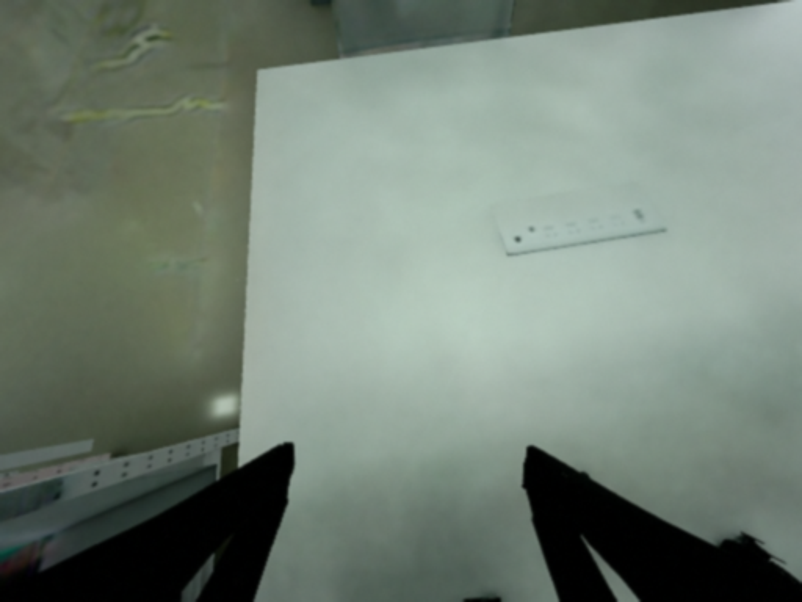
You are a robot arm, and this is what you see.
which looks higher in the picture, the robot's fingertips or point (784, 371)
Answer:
Point (784, 371)
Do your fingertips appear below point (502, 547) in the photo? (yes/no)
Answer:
No
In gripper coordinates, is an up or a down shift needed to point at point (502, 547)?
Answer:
Down
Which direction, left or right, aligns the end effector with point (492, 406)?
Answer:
Right
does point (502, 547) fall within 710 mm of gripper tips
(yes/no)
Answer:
Yes
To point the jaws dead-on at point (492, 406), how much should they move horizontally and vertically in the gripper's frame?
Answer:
Right by 124 mm and down by 148 mm
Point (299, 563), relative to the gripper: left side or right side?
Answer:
Left
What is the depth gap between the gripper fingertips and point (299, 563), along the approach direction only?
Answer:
146 mm
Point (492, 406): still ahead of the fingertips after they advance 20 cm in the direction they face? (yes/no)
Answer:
Yes
